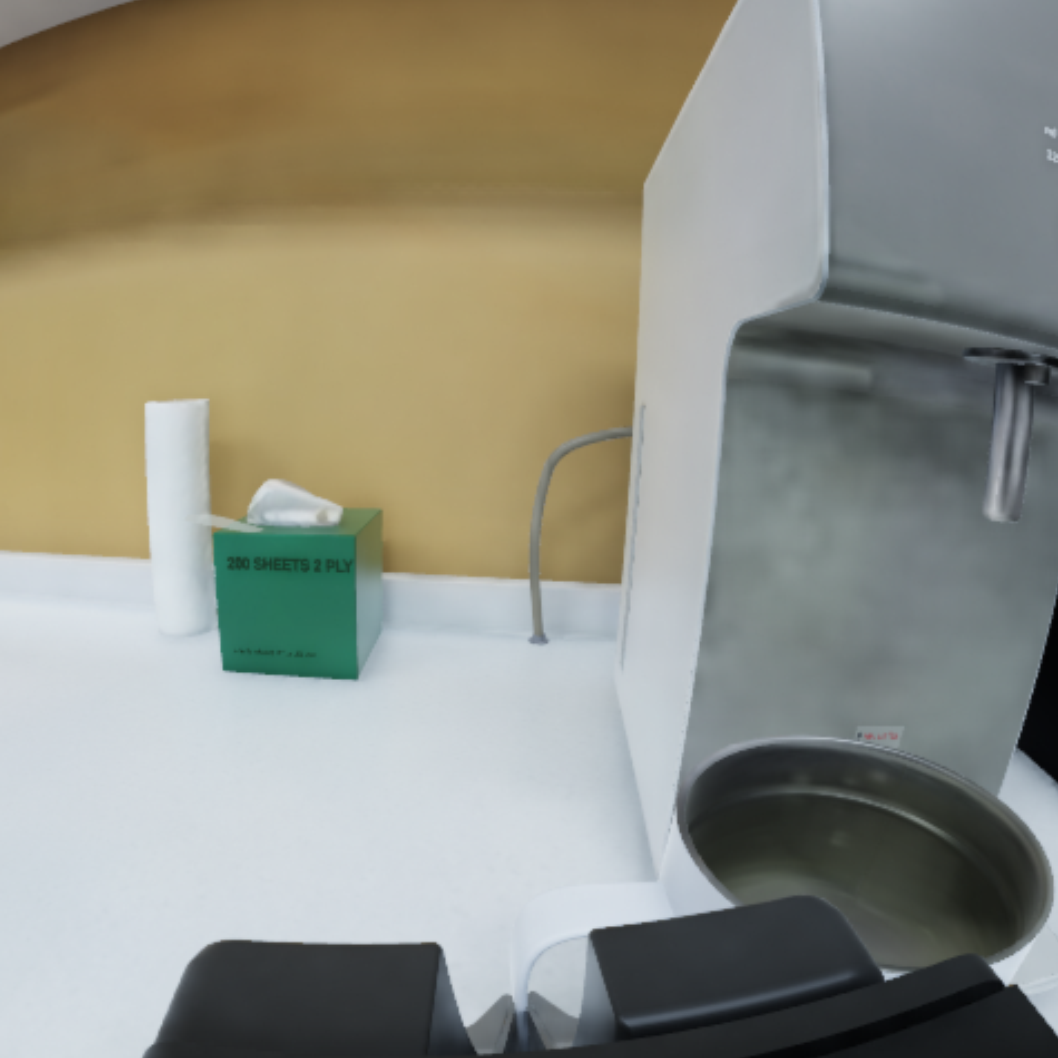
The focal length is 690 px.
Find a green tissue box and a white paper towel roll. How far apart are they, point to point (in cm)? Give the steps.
Green tissue box: pixel (286, 595), depth ≈ 50.3 cm
White paper towel roll: pixel (179, 479), depth ≈ 54.5 cm
Difference across the image ≈ 15.4 cm
Depth difference = 54.5 − 50.3 = 4.2 cm
Straight-line distance = √(difference across the image² + depth difference²) = √(15.4² + 4.2²) = 16.0 cm
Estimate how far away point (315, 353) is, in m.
0.598
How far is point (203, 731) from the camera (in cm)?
42.2
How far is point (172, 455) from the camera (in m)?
0.536
